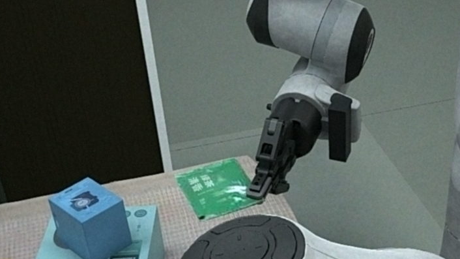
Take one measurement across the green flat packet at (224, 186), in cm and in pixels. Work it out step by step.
Actual size ≈ 8.8 cm
Edges: (187, 198), (249, 178)
Apparent size = √((249 − 187)² + (198 − 178)²) = 65 px
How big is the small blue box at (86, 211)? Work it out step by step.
Actual size ≈ 11.5 cm
Edges: (72, 185), (111, 256)
Apparent size = √((111 − 72)² + (256 − 185)²) = 81 px
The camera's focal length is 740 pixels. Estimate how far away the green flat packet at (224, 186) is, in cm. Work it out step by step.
Distance = focal length × actual size / apparent size = 740 × 8.8 / 65 = 100.2 cm
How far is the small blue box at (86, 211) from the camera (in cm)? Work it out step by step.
Distance = focal length × actual size / apparent size = 740 × 11.5 / 81 = 105.1 cm
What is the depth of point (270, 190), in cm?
99.4
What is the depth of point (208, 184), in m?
0.97
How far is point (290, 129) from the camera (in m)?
1.01
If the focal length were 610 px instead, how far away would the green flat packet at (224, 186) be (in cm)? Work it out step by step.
Distance = focal length × actual size / apparent size = 610 × 8.8 / 65 = 82.6 cm
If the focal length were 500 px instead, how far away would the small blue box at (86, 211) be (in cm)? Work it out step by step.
Distance = focal length × actual size / apparent size = 500 × 11.5 / 81 = 71.0 cm
